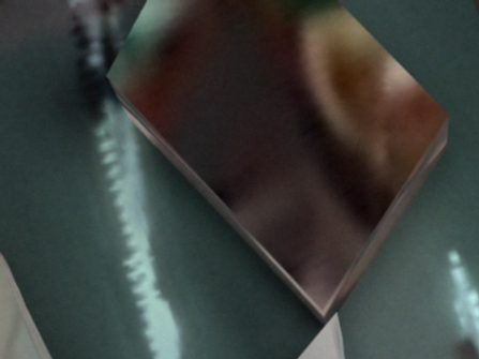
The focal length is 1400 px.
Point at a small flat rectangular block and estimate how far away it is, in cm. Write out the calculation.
Pixel: (302, 196)
Edge pixels: (202, 194), (371, 35)
Size in the image = sqrt((371 - 202)^2 + (194 - 35)^2) = 232 px
Real size ≈ 6.6 cm
Distance = focal length * real size / size in the image = 1400 * 6.6 / 232 = 39.8 cm
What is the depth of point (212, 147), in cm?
38.7
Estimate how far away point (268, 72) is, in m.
0.39
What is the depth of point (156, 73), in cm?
39.0
